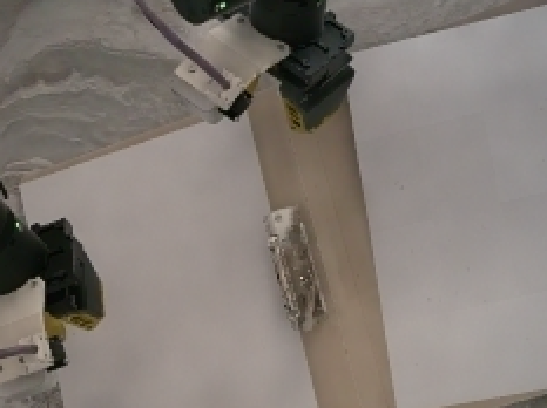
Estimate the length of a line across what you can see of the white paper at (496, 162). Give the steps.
Actual size ≈ 29.6 cm
Edges: (472, 23), (537, 391)
Size in pixels = √((537 − 472)² + (391 − 23)²) = 374 px
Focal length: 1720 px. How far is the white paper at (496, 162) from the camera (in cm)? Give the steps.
Depth = focal length × actual size ÷ size in pixels = 1720 × 29.6 ÷ 374 = 136.1 cm
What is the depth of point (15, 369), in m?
1.248
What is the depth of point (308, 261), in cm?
137.5
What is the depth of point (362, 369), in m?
1.348
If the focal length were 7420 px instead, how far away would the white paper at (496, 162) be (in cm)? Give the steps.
Depth = focal length × actual size ÷ size in pixels = 7420 × 29.6 ÷ 374 = 587.3 cm
